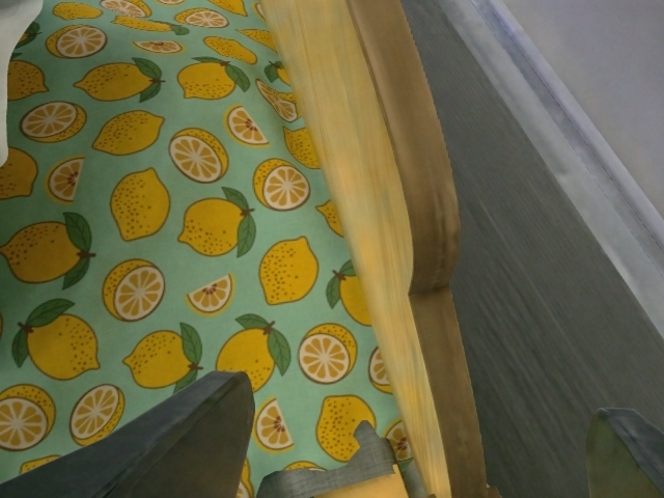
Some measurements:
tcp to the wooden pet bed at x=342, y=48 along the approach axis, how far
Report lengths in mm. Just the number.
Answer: 73
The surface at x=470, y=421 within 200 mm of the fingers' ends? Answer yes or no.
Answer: yes
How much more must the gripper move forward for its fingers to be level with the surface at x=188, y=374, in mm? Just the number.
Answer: 89
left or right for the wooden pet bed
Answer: left
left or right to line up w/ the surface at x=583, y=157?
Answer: right
